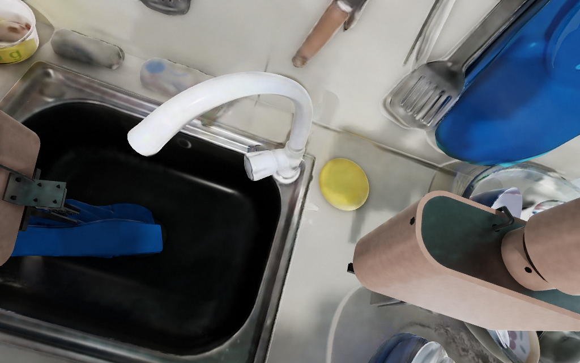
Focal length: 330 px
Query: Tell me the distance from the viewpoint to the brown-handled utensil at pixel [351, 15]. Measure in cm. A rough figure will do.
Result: 41
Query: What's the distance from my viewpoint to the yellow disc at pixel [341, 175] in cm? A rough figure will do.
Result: 58
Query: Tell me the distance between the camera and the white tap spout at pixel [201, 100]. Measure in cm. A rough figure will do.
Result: 27
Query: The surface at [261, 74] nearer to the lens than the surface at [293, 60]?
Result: Yep
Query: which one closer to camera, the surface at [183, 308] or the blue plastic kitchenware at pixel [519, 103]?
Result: blue plastic kitchenware at pixel [519, 103]
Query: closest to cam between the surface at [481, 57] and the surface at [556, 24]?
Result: surface at [556, 24]
